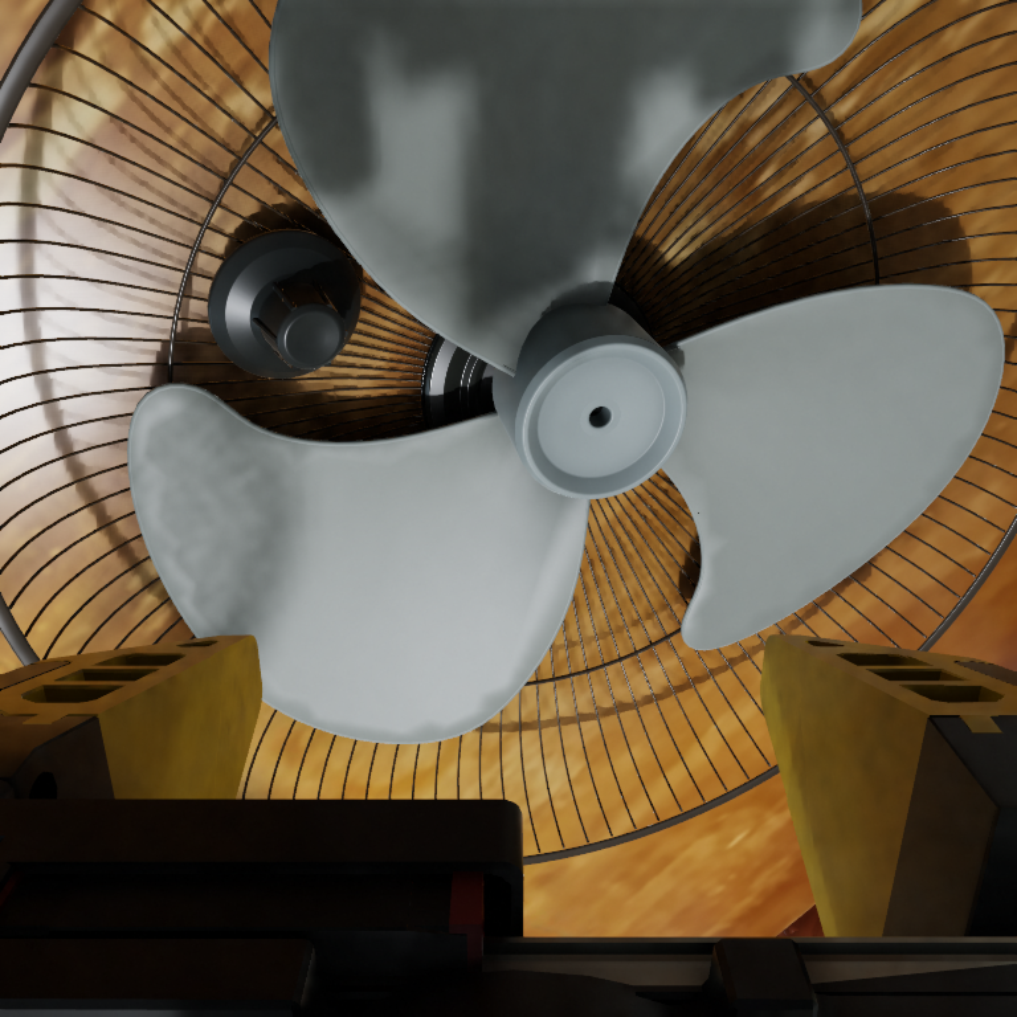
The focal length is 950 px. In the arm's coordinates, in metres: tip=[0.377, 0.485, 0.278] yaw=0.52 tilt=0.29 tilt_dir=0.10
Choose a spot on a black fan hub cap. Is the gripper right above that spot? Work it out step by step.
Black fan hub cap: pixel (272, 298)
Going straight down, the gripper lands at: (355, 305)
Offset right in the image ≈ -0.031 m
Offset up in the image ≈ 0.011 m
Image right, in the arm's axes = (cos(yaw), sin(yaw)) = (cos(0.52), sin(0.52)) = (0.868, 0.497)
Image up, in the arm's axes = (-sin(yaw), cos(yaw)) = (-0.497, 0.868)
Move = offset right × image right + offset up × image up = -0.031 × (0.868, 0.497) + 0.011 × (-0.497, 0.868) = (-0.032, -0.006) m
New position = tip + move = (0.377, 0.485) + (-0.032, -0.006) = (0.345, 0.479) m
Distance to move = √((-0.032)² + (-0.006)²) = 0.033 m
Lined up (within 0.02 m)? 0.033 ≥ 0.02, so no
